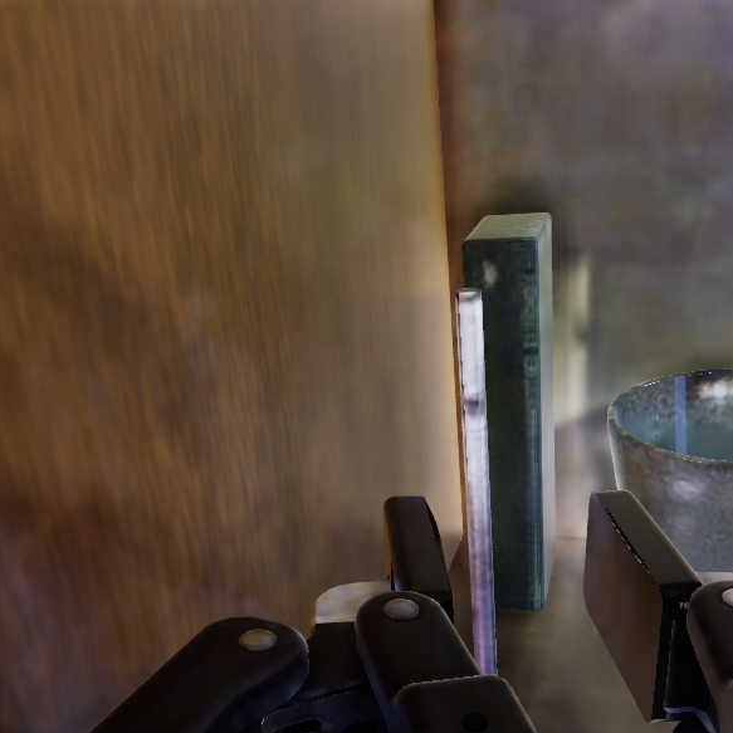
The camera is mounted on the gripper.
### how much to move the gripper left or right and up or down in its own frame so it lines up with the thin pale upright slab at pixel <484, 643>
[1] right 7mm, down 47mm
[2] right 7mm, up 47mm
[1] right 7mm, down 47mm

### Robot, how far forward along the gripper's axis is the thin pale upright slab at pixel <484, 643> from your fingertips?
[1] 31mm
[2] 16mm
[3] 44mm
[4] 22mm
[3] 44mm

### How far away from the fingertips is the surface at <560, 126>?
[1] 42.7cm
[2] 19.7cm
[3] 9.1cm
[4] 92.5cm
[2] 19.7cm

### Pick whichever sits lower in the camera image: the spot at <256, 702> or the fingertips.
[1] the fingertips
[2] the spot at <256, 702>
[2] the spot at <256, 702>

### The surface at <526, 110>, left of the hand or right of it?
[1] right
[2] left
[1] right

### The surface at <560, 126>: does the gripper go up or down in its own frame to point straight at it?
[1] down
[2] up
[2] up

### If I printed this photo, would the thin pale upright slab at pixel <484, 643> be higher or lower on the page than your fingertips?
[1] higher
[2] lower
[2] lower

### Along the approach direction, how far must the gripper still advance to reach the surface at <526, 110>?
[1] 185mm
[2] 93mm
[1] 185mm

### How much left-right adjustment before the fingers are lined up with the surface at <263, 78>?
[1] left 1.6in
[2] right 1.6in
[1] left 1.6in

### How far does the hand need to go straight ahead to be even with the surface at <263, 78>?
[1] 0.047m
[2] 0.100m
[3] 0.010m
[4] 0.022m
[1] 0.047m

